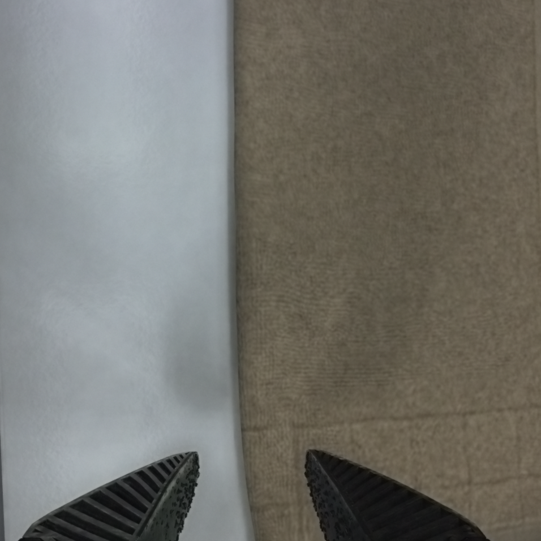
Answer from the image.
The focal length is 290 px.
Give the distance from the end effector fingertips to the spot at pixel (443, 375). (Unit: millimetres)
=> 100 millimetres.
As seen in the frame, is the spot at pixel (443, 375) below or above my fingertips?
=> Above.
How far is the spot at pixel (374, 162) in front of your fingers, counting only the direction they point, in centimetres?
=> 2.3 centimetres.
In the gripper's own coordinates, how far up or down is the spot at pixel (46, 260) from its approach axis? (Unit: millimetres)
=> 78 millimetres up.
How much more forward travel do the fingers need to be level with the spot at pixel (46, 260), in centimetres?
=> 0.9 centimetres.
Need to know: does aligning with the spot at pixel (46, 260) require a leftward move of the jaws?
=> Yes.
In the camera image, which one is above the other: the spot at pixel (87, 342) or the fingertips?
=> The spot at pixel (87, 342).
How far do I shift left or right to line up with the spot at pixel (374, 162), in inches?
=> 2.3 inches right.
